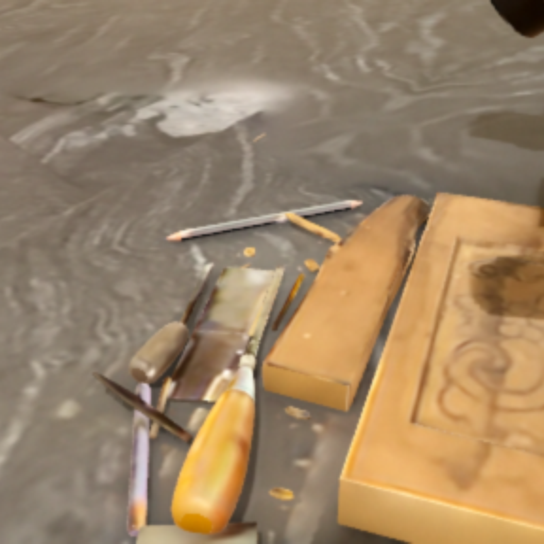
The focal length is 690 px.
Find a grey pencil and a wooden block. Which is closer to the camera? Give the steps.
Grey pencil: pixel (331, 206), depth ≈ 60.6 cm
Wooden block: pixel (342, 284), depth ≈ 48.3 cm
Compare the depths: 48.3 < 60.6
Closer: wooden block
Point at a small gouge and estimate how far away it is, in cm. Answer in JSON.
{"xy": [157, 357], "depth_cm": 42.2}
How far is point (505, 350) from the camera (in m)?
0.406
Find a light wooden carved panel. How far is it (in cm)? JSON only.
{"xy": [480, 442], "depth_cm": 34.6}
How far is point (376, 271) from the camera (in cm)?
49.7
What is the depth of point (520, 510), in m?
0.313
